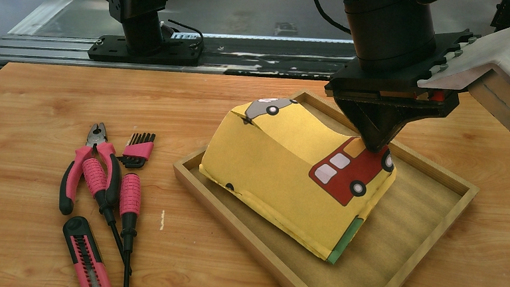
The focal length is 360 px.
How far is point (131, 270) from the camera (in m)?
0.352
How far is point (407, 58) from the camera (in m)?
0.256
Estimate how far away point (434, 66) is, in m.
0.250
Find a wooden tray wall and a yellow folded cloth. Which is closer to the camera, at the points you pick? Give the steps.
Wooden tray wall: at (414, 159), depth ≈ 43.3 cm
Yellow folded cloth: at (320, 194), depth ≈ 35.2 cm
Compare the depths: 35.2 < 43.3
Answer: yellow folded cloth
